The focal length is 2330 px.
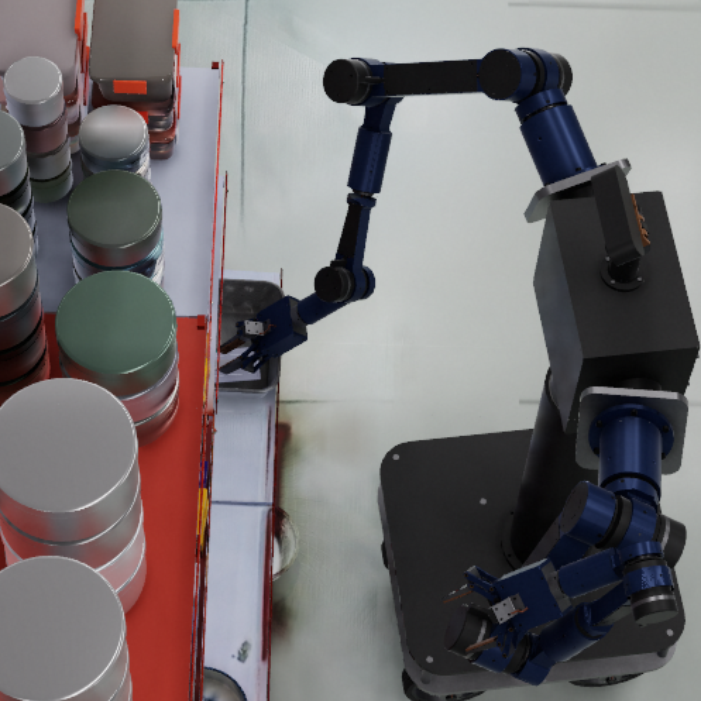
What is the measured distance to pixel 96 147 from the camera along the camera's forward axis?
11.595ft

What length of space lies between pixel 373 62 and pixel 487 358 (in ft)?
4.208

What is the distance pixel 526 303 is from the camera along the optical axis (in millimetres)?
5142

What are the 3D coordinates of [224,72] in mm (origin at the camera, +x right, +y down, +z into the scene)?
(-293, -648, 5427)

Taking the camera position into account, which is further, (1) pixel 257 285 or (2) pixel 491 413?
(2) pixel 491 413

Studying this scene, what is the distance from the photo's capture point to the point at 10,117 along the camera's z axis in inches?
134.68

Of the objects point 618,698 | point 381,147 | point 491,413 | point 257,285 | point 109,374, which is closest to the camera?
point 109,374

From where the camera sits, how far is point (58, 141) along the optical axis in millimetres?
3575

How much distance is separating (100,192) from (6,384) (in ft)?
1.039

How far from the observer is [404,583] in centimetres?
436.7

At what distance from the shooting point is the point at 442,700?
4.621m

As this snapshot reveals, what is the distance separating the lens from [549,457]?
13.161 feet

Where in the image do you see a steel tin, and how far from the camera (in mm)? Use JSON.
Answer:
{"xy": [68, 653], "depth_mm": 2893}

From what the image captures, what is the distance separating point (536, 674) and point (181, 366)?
2.348ft

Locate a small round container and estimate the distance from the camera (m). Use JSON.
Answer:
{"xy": [110, 127], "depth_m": 3.554}

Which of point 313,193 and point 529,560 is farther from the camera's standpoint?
point 313,193

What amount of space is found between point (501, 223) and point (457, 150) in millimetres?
220

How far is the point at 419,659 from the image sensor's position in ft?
14.078

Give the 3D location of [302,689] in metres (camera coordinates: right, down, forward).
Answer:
(-0.096, 0.677, 4.664)
